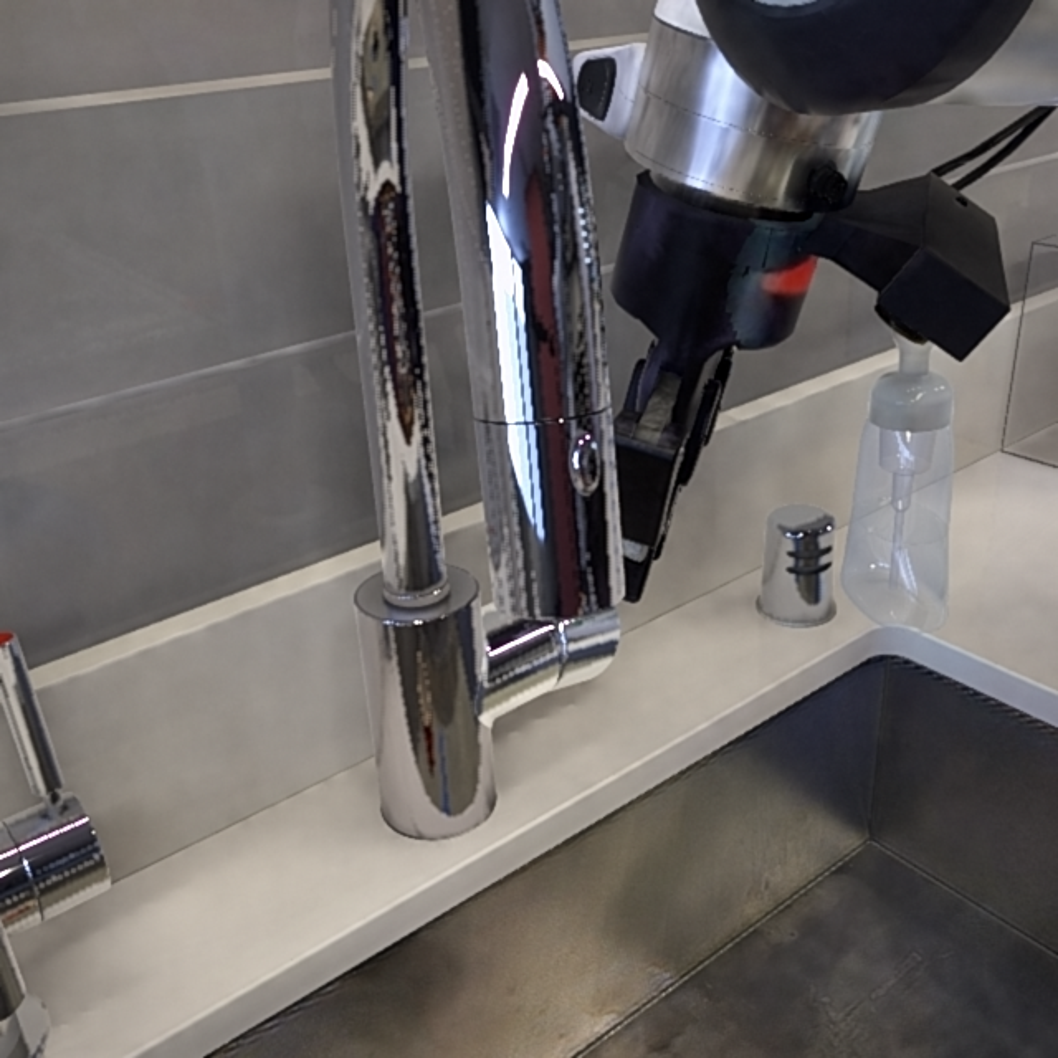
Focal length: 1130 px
How much is the width of the clear soap pump bottle seen at (918, 473), in cm? Round it. ~5 cm
What size is the clear soap pump bottle seen at (918, 473) along its longest edge, in cm? Round it. ~11 cm
I'd like the distance from the camera to the clear soap pump bottle seen at (918, 473). I need it in cm. Round it. ~58 cm
